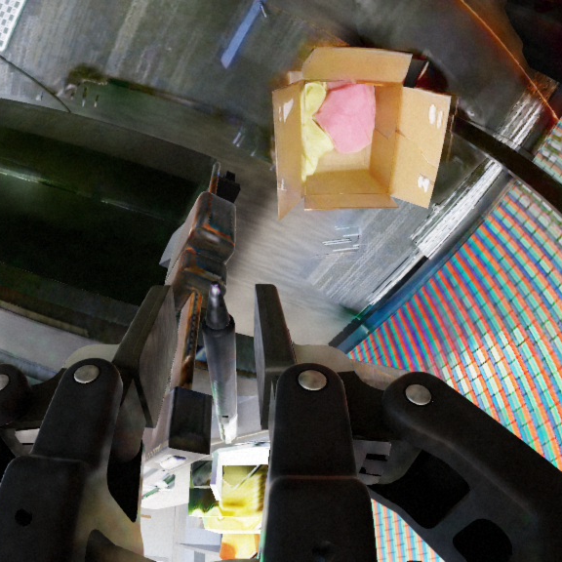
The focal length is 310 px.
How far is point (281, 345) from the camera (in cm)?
6.2
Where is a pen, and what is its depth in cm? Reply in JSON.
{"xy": [215, 323], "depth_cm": 9.1}
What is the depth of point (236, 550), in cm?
19.9
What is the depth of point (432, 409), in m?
0.040
